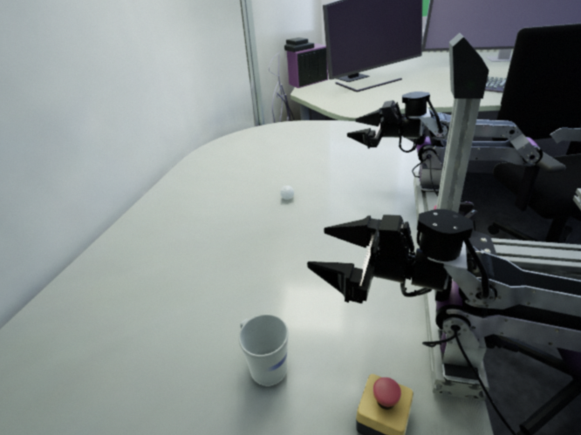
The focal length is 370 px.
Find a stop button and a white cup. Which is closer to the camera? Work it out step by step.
Stop button: at (374, 407), depth ≈ 54.4 cm
White cup: at (261, 329), depth ≈ 66.0 cm
Comparison: 54.4 < 66.0
Closer to the camera: stop button
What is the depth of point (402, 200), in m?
1.111
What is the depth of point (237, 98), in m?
1.634
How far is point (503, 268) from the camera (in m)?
0.523
